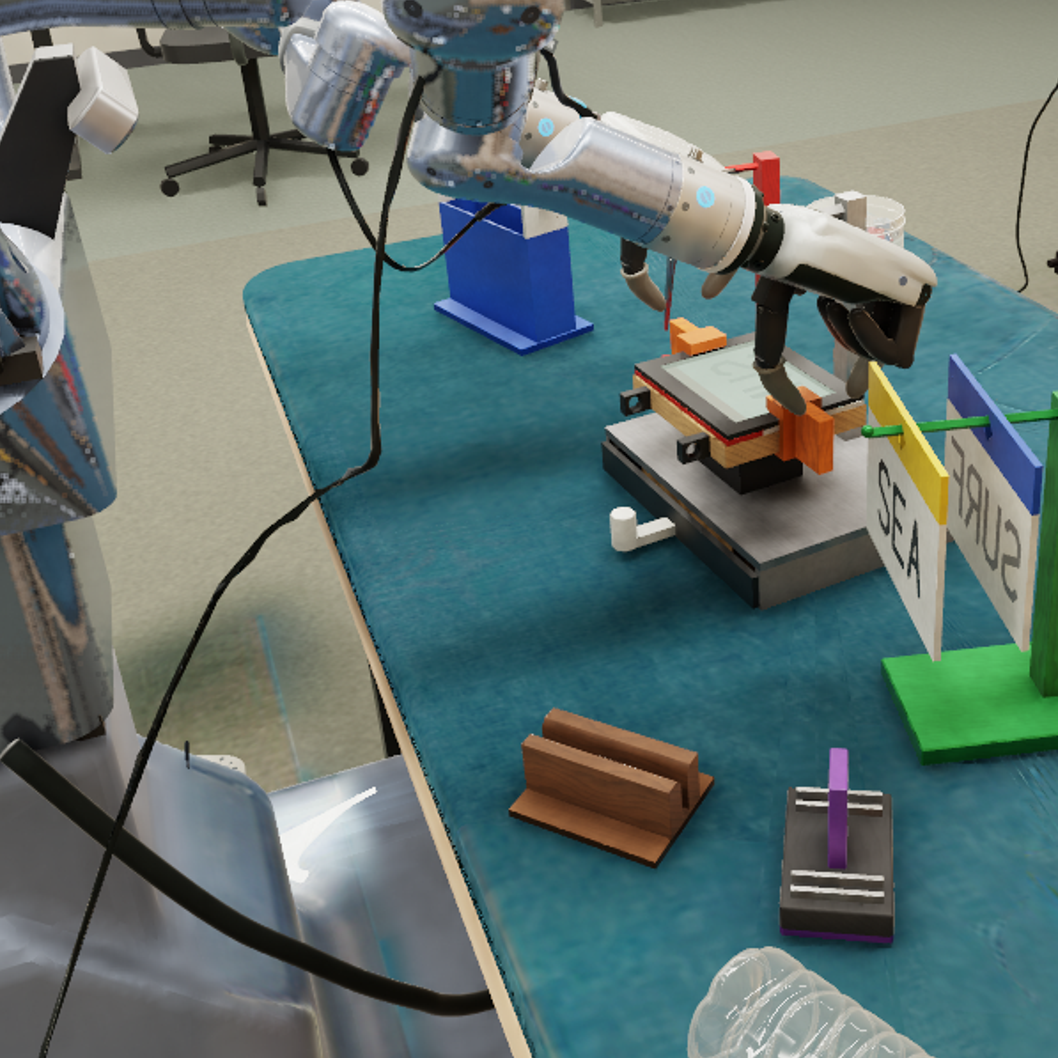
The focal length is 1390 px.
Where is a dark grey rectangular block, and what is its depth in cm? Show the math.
Pixel: (849, 892)
Opposite edges: (837, 748), (837, 939)
Size in the image = 939 − 748 = 191 px
Real size ≈ 8.8 cm
Distance = focal length × real size ÷ size in the image = 1390 × 8.8 ÷ 191 = 64.0 cm
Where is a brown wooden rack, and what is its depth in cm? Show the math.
Pixel: (578, 801)
Opposite edges: (523, 759), (692, 816)
Size in the image = √((692 − 523)² + (816 − 759)²) = 178 px
Real size ≈ 9.6 cm
Distance = focal length × real size ÷ size in the image = 1390 × 9.6 ÷ 178 = 75.0 cm
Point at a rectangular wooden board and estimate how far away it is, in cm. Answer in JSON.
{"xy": [732, 452], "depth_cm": 91.2}
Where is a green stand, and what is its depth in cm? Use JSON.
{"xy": [989, 707], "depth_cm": 79.2}
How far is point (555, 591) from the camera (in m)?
0.948
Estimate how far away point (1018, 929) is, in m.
0.667
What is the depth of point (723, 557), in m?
0.930
